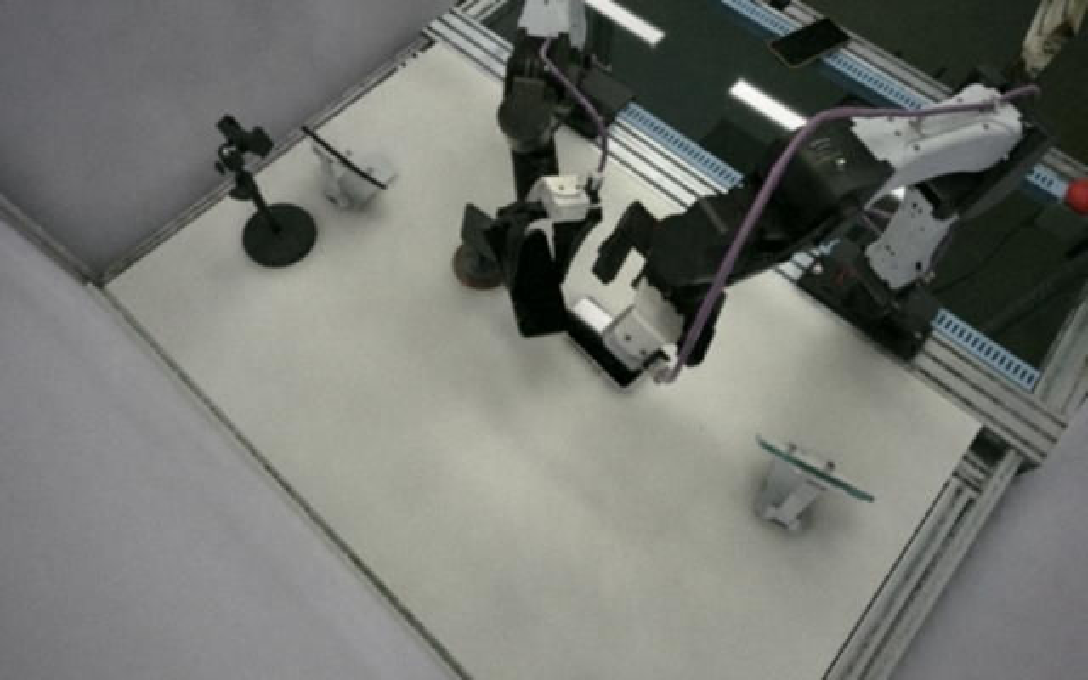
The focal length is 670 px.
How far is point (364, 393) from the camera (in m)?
0.954
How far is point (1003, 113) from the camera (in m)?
0.571
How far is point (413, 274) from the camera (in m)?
1.037
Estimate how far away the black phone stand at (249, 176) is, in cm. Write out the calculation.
Actual size ≈ 23.1 cm
Endpoints: (221, 119), (293, 263)
Apparent size = sqrt((293 - 221)^2 + (263 - 119)^2) = 161 px
Distance = focal length * actual size / apparent size = 670 * 23.1 / 161 = 96.1 cm
